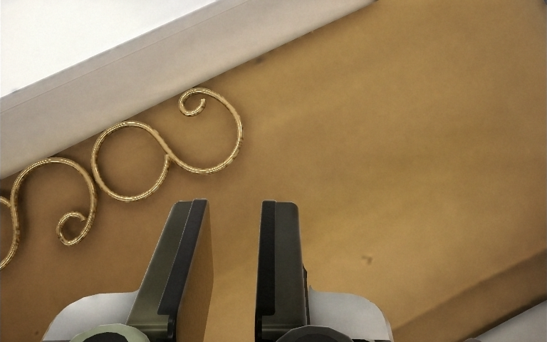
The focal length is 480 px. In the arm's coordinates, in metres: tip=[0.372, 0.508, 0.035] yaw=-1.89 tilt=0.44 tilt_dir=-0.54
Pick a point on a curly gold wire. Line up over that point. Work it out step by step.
Curly gold wire: pixel (92, 210)
Where the gripper would land: (230, 210)
Gap right in the image ~ -0.059 m
Gap up in the image ~ 0.000 m
Image right, in the arm's axes = (cos(yaw), sin(yaw)) = (cos(-1.89), sin(-1.89)) = (-0.314, -0.949)
Image up, in the arm's axes = (-sin(yaw), cos(yaw)) = (0.949, -0.314)
Move = gap right * image right + gap up * image up = -0.059 * (-0.314, -0.949) + 0.000 * (0.949, -0.314) = (0.019, 0.056) m
New position = tip + move = (0.372, 0.508) + (0.019, 0.056) = (0.391, 0.564) m
Length of the move = sqrt(0.019**2 + 0.056**2) = 0.059 m
Lined up already (within 0.02 m)? 0.059 >= 0.02, so no
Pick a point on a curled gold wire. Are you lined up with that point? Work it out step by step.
Curled gold wire: pixel (168, 157)
Where the gripper would land: (230, 210)
Gap right in the image ~ -0.027 m
Gap up in the image ~ 0.023 m
Image right, in the arm's axes = (cos(yaw), sin(yaw)) = (cos(-1.89), sin(-1.89)) = (-0.314, -0.949)
Image up, in the arm's axes = (-sin(yaw), cos(yaw)) = (0.949, -0.314)
Move = gap right * image right + gap up * image up = -0.027 * (-0.314, -0.949) + 0.023 * (0.949, -0.314) = (0.030, 0.018) m
New position = tip + move = (0.372, 0.508) + (0.030, 0.018) = (0.402, 0.526) m
Length of the move = sqrt(0.030**2 + 0.018**2) = 0.035 m
Lined up (within 0.02 m)? 0.035 >= 0.02, so no
